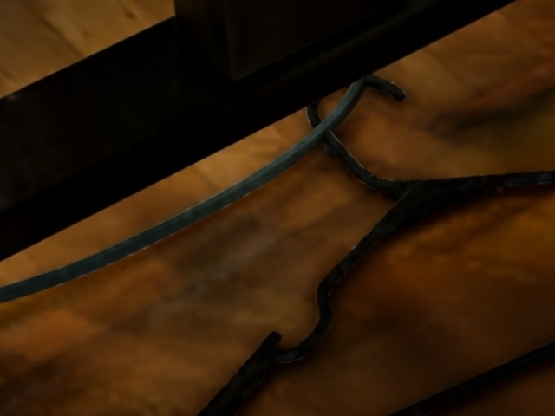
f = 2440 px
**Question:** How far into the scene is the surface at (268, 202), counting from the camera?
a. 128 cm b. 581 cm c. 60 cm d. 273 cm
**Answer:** a

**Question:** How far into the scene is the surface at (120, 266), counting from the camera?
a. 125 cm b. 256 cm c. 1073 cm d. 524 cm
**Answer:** a

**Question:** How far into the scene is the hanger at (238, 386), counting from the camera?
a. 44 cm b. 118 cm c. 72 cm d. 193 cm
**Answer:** b

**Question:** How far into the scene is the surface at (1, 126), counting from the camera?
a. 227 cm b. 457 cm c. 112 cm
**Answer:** c

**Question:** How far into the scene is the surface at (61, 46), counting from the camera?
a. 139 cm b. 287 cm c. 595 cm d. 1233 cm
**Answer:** a

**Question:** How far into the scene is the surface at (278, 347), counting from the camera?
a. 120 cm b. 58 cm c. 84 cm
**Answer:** a

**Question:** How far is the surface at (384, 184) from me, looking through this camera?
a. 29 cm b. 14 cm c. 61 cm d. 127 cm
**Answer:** d

